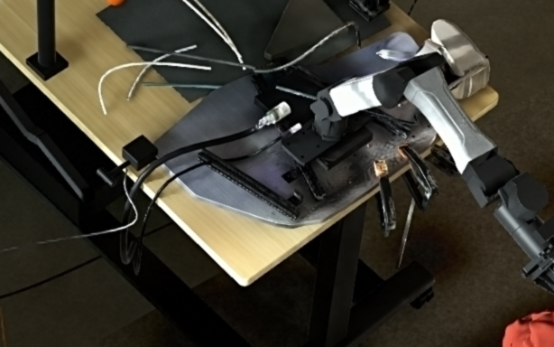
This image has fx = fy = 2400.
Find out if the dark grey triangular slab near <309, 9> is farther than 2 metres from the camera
Yes
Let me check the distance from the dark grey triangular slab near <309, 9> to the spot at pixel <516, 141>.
0.98 metres
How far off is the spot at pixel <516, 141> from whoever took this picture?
5.56 metres
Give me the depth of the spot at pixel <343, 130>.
4.53 metres
